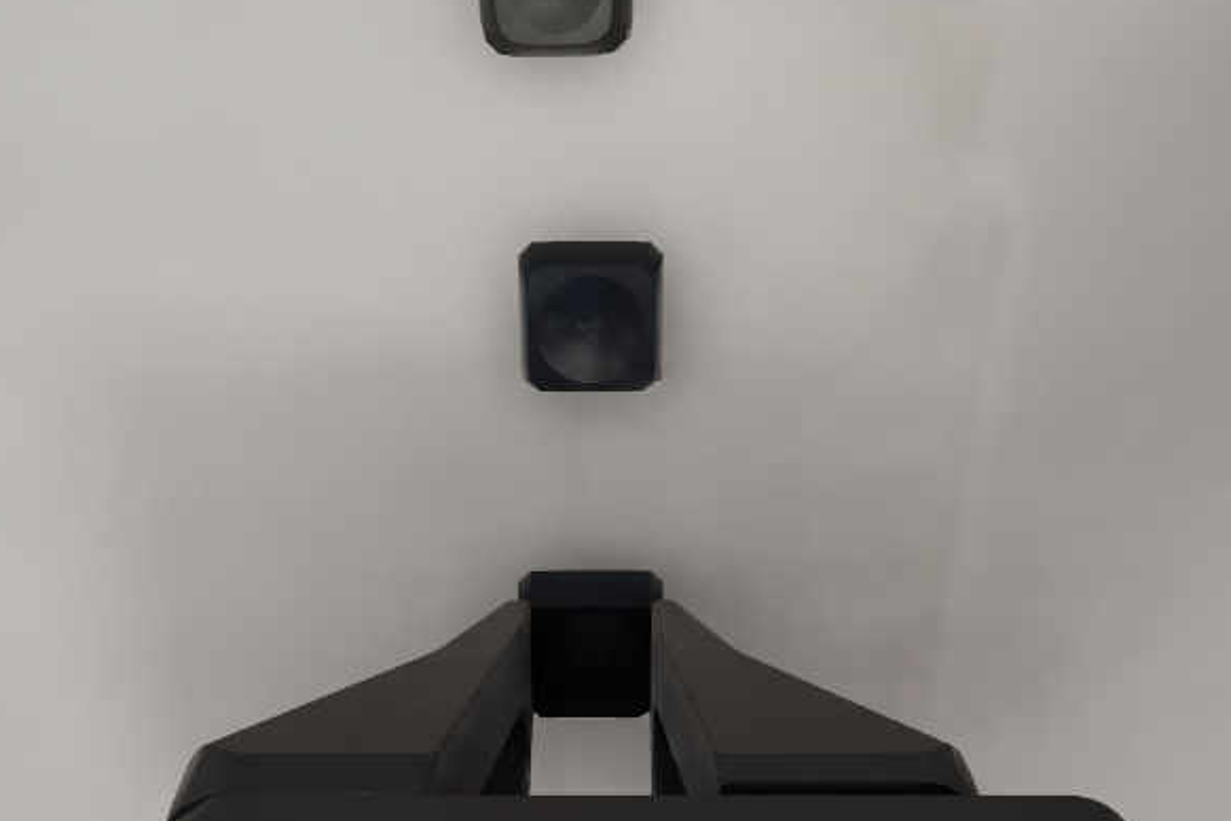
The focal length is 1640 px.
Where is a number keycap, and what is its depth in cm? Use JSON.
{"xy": [603, 299], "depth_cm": 19.7}
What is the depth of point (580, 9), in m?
0.18
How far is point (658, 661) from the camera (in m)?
0.17
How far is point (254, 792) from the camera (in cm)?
11.8
